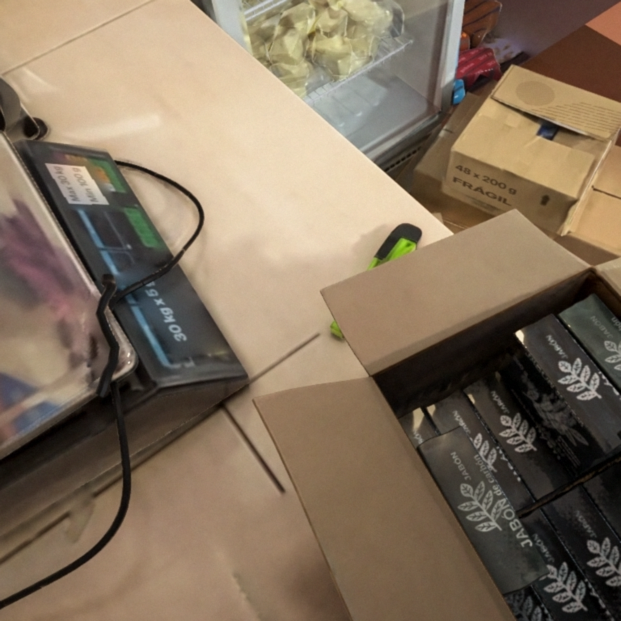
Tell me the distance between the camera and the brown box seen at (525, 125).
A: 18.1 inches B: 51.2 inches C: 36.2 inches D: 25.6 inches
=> B
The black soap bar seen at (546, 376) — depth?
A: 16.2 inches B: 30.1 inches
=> A
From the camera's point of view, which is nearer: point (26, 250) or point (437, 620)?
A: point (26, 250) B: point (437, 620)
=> B
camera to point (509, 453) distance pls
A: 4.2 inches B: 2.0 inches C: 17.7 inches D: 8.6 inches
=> C
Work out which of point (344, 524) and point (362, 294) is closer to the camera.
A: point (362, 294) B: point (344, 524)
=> B
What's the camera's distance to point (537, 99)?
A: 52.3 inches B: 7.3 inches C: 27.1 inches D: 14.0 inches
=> A
